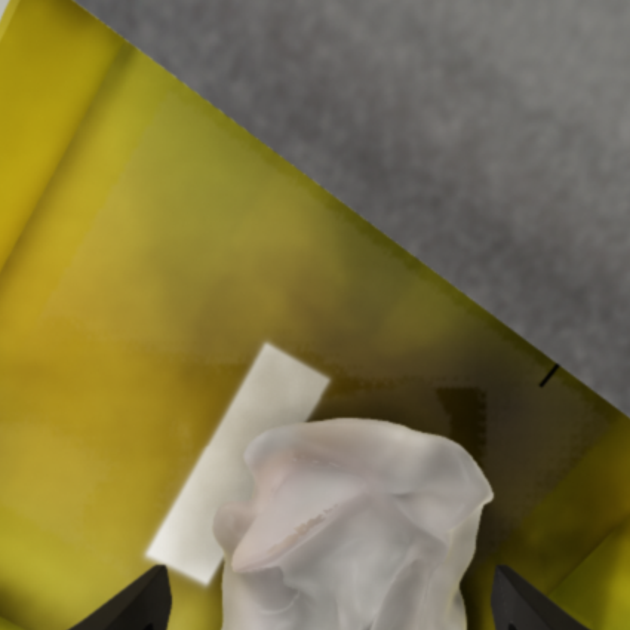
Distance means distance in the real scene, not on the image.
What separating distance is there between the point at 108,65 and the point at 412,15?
85 millimetres

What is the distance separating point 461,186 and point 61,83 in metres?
0.092

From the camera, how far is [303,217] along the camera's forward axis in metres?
0.145

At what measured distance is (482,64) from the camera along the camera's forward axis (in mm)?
88

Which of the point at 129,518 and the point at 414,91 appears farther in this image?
the point at 129,518

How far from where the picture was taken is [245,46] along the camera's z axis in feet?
0.295

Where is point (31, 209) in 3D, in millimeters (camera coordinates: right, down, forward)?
(-72, -25, 147)

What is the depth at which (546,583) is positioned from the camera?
0.511ft

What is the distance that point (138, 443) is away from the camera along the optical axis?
0.511 feet

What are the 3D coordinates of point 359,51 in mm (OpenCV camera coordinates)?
(7, -39, 89)

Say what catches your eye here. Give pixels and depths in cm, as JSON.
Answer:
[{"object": "white crumpled cloth", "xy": [326, 624], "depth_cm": 13.9}]

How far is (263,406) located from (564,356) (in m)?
0.086

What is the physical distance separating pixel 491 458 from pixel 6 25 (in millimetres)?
147

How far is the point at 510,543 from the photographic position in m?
0.154

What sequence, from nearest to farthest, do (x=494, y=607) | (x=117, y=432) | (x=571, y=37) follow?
(x=571, y=37) < (x=494, y=607) < (x=117, y=432)

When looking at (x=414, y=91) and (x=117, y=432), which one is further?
(x=117, y=432)

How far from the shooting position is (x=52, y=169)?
14.5 cm

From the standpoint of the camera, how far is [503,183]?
9.0cm
